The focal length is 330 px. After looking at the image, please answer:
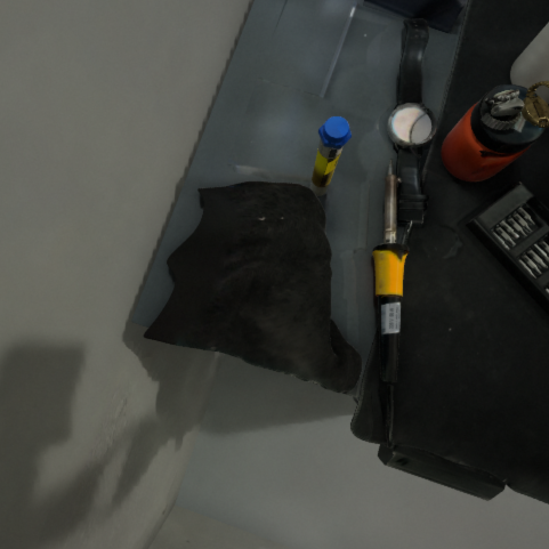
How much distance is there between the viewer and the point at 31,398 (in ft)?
0.718

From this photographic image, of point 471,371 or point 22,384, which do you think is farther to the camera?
point 471,371

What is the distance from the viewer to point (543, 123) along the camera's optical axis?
0.273 metres

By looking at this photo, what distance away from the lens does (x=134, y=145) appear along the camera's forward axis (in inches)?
9.81

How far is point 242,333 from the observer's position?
0.283 metres

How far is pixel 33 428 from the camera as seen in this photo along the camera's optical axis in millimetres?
230

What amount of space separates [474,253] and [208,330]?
0.262 metres

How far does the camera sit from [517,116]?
269 mm

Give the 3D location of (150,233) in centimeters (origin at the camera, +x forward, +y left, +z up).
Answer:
(31.7, 12.0, 3.9)

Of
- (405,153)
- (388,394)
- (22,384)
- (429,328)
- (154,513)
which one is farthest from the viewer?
(154,513)

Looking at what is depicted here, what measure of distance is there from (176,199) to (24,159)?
0.194 metres

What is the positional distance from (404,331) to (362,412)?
84 mm

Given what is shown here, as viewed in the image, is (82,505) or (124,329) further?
(82,505)

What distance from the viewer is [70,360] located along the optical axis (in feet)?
0.818

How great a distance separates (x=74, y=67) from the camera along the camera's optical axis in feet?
0.576

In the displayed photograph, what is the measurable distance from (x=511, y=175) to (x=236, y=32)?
1.101ft

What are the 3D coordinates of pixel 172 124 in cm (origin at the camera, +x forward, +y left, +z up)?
(29.9, 9.2, 13.4)

